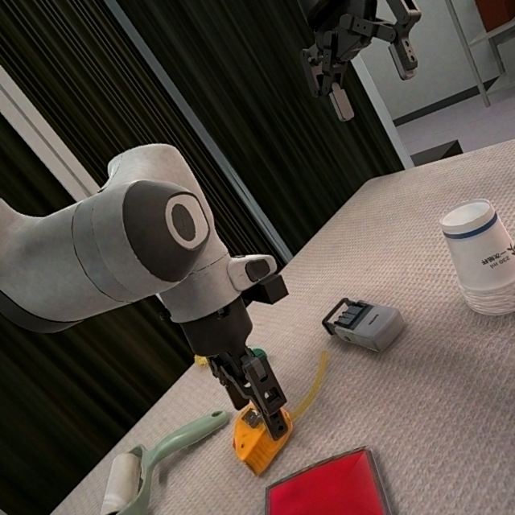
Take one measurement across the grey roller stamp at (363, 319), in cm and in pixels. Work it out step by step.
Physical span: about 6.4 cm
Edges: (356, 343), (369, 301)
Span in the image = sqrt((369 - 356)^2 + (343 - 301)^2) = 44 px
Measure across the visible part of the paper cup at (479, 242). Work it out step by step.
Physical span: about 11.0 cm
Edges: (467, 200), (494, 295)
Span in the image = sqrt((494 - 467)^2 + (295 - 200)^2) = 99 px
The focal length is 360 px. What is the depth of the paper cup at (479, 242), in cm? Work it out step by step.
Depth = focal length * physical span / span in the image = 360 * 11.0 / 99 = 40.0 cm
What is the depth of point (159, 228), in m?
0.270
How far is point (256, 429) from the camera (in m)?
0.428
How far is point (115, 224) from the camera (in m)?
0.260
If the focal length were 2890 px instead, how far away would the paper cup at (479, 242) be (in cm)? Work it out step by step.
Depth = focal length * physical span / span in the image = 2890 * 11.0 / 99 = 321.1 cm
